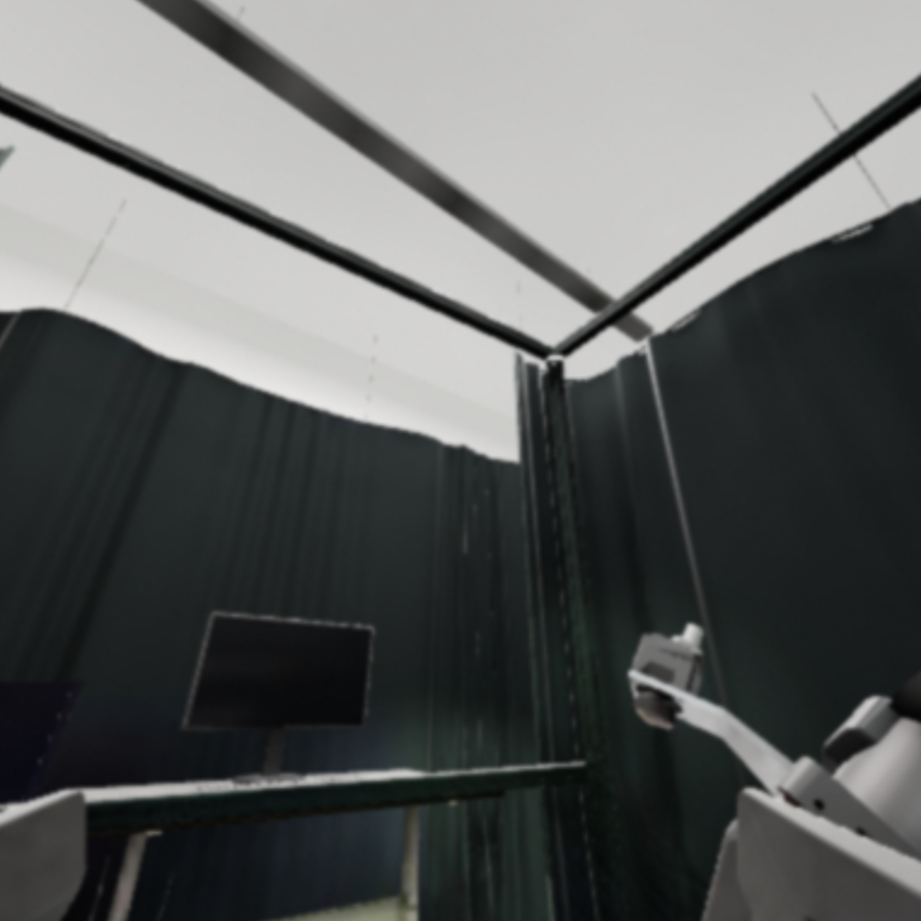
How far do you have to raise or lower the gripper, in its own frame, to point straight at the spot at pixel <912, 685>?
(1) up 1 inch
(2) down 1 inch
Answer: 2
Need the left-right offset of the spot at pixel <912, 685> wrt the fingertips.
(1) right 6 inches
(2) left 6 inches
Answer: 1
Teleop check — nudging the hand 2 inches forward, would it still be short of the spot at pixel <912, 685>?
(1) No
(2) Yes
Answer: 2
